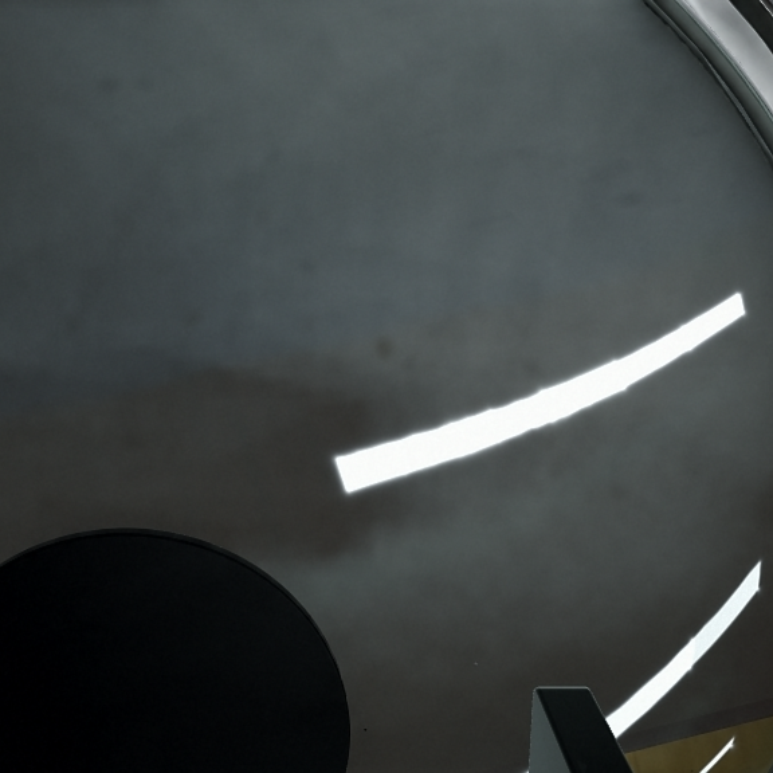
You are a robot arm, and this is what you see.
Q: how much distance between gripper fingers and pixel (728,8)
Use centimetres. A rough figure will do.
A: 14 centimetres.
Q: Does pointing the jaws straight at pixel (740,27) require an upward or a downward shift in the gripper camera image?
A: Up.
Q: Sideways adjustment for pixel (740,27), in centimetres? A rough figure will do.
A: Right by 8 centimetres.
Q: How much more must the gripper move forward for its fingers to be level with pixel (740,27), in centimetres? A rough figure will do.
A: 4 centimetres.
